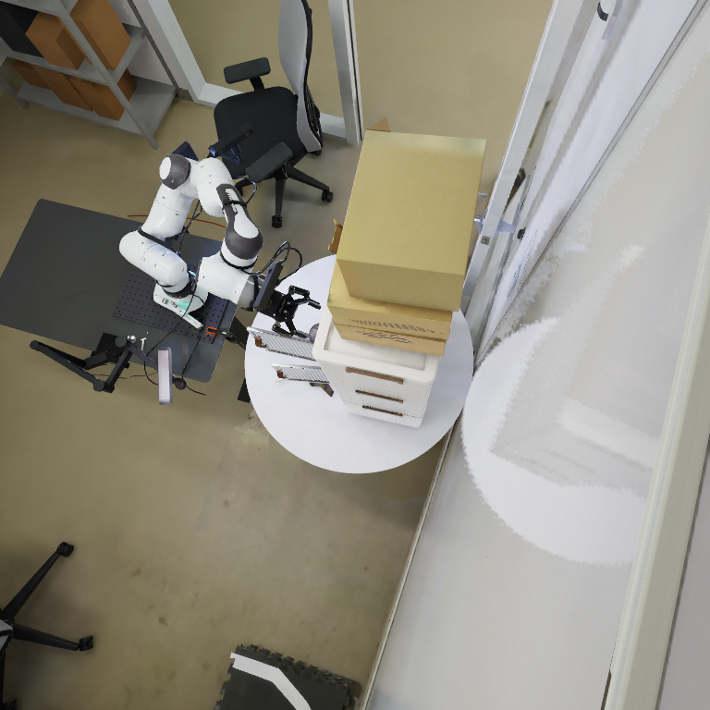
Find the difference in distance from the camera, the office chair @ x=7, y=621 versus the brown cardboard box @ x=402, y=342. Use feet. Tell me briefly.

About 3.1 feet.

Give the depth of the white door @ x=549, y=45 relative to the camera. Use feet. Answer in a sentence.

The depth is 3.4 feet.

What is the direct line distance between the white door @ x=549, y=45 and the spot at x=203, y=273 (feet)? Answer in a sentence.

I get 3.1 feet.

What's the depth of the spot at x=110, y=431 in this frame (feet)? Answer in a sentence.

The camera is 9.1 feet from the spot at x=110, y=431.

the spot at x=359, y=208 further from lens than the spot at x=531, y=519

Yes.

